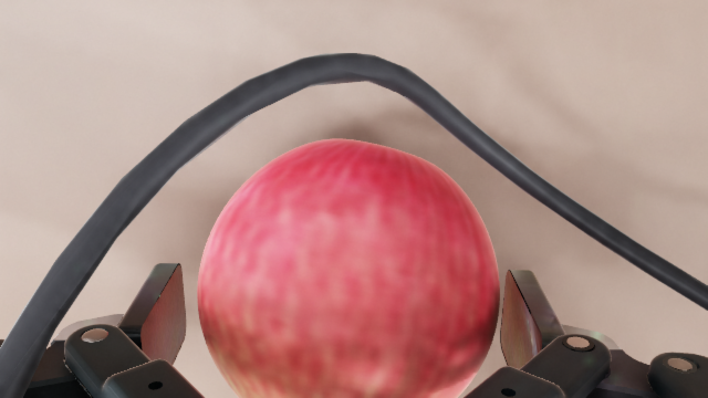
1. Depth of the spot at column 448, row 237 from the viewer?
It's 16.1 centimeters away.
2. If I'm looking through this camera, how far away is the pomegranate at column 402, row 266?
Around 15.2 centimeters.
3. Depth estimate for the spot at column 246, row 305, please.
About 15.5 centimeters.
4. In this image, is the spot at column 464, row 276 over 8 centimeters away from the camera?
yes
